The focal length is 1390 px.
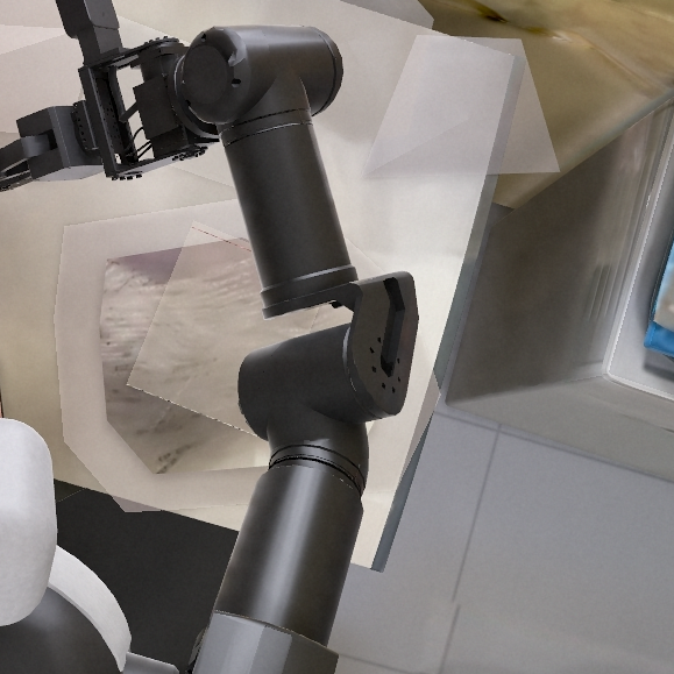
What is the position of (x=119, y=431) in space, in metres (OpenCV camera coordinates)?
(-0.208, 0.090, 1.330)

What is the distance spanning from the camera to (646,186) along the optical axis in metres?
1.460

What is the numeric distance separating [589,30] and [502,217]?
853mm

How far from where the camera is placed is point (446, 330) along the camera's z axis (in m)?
1.382

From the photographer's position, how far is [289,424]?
1050 mm

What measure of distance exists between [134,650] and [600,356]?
2.653ft

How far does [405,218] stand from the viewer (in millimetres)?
1388

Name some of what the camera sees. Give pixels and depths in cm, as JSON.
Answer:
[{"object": "translucent white sheet", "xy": [451, 118], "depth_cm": 139.4}]

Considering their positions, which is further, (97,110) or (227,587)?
(97,110)

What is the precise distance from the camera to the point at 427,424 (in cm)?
137.2

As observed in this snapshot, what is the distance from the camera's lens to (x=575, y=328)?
1580 millimetres

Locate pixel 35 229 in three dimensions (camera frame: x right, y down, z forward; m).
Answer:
(-0.291, -0.104, 1.344)

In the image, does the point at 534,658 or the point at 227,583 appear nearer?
the point at 227,583

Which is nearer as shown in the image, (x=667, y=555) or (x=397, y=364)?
(x=397, y=364)

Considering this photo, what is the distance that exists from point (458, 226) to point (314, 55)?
0.323 metres

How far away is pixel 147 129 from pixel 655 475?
1.381 m

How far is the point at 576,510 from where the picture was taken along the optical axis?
7.463ft

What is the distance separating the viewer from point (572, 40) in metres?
1.498
